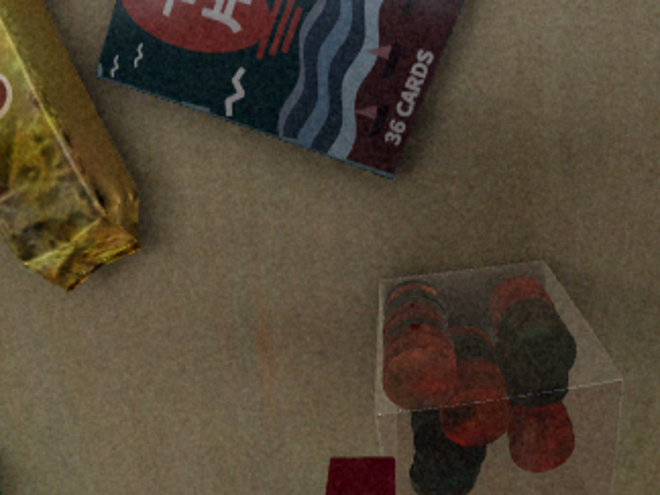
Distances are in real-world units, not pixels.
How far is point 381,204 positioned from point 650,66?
0.482ft

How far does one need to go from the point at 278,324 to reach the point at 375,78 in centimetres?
13.6

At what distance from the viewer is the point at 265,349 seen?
31.8 cm

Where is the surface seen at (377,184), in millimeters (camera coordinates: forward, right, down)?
(283, 22, -30)

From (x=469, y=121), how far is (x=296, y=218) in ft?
0.309

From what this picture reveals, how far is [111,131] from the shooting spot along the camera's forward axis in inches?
11.27

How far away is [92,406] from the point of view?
13.51 inches

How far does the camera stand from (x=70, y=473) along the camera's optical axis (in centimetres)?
36.5

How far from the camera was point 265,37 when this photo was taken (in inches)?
9.77

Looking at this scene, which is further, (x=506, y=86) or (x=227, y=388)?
(x=227, y=388)

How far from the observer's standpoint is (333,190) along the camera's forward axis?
11.27 inches

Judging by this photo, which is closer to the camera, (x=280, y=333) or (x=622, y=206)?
(x=622, y=206)

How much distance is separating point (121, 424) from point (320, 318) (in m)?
0.147

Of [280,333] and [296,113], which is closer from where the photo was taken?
[296,113]

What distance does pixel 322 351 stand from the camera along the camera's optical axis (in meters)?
0.315

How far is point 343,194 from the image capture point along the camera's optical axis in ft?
0.940

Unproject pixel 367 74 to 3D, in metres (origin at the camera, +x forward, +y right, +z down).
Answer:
(0.250, 0.015, -0.073)
